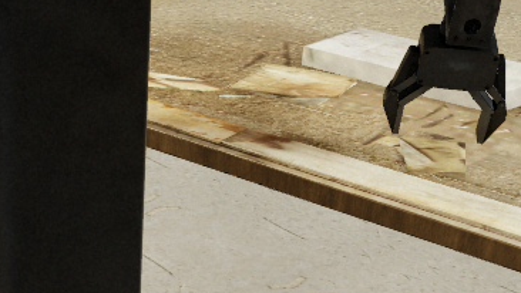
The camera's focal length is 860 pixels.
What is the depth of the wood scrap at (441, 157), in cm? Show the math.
True size ≈ 6.9 cm
Edges: (403, 153), (465, 160)
Size in the image = √((465 - 403)² + (160 - 153)²) = 62 px
Distance from the camera = focal length × true size / size in the image = 860 × 6.9 / 62 = 95.7 cm
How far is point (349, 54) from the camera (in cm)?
126.0
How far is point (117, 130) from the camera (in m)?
0.72
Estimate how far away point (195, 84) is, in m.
1.19
